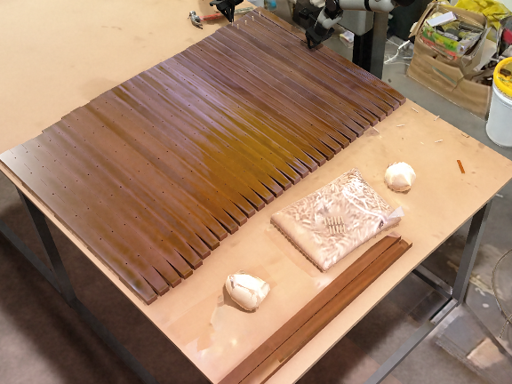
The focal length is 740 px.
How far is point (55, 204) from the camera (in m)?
2.356
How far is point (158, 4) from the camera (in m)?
3.127
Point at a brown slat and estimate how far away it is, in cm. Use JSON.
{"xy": [283, 141], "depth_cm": 256.1}
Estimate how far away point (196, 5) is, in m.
3.127
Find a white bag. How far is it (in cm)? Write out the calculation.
Pixel: (404, 172)
Edge pixels: (385, 171), (414, 181)
Size in the image = sqrt((414 - 385)**2 + (181 - 171)**2) = 31 px
True size ~ 10.3 cm
Depth = focal length * true size / size in the image = 740 * 10.3 / 31 = 245.9 cm
